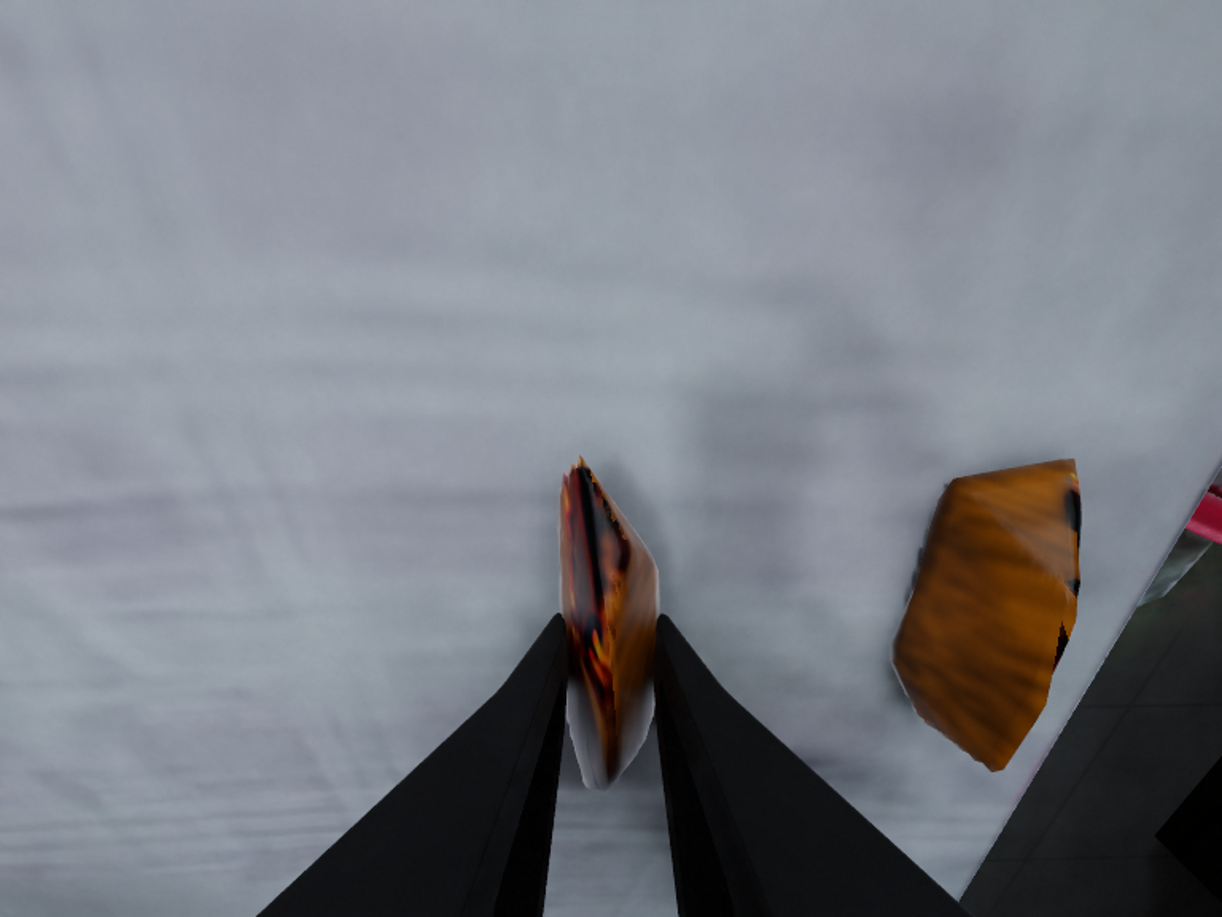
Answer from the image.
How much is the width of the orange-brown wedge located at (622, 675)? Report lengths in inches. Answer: 0.8 inches.
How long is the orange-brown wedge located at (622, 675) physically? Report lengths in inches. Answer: 2.2 inches.
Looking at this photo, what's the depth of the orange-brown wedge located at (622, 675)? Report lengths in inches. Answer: 3.1 inches.
